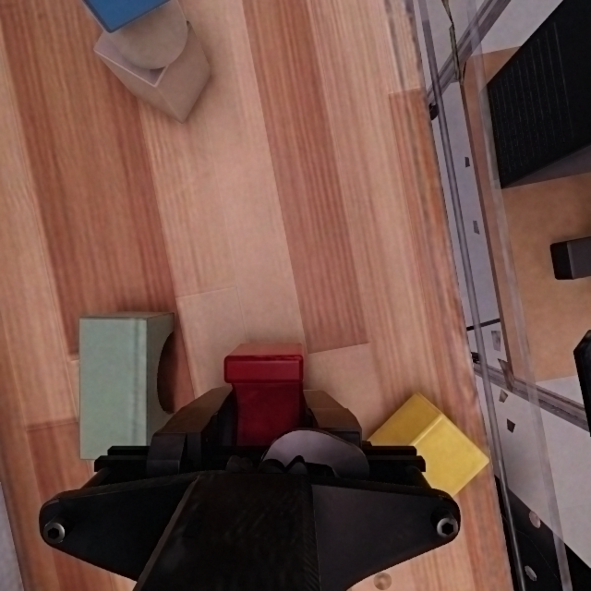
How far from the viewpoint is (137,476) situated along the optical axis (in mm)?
97

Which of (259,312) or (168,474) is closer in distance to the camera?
(168,474)

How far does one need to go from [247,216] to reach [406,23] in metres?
0.120

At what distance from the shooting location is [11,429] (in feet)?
0.528

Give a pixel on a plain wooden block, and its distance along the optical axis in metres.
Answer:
(168,89), 0.132 metres

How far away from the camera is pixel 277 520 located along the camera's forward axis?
61 mm

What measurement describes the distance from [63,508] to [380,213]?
0.155 m

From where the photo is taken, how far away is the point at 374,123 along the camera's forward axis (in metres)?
0.153

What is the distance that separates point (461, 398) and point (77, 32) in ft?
0.855

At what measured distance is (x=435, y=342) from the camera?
15.5cm

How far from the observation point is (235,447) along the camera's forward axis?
0.103 metres

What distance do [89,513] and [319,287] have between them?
115mm

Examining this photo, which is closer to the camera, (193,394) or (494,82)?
(193,394)

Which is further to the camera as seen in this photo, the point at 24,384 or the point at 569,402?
the point at 569,402

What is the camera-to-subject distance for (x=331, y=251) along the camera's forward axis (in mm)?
155

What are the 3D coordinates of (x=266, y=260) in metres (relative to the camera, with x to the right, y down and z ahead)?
(-0.014, -0.017, 0.156)

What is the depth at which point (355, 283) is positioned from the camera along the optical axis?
0.509ft

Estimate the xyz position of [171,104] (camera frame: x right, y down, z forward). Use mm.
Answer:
(-55, -84, 139)
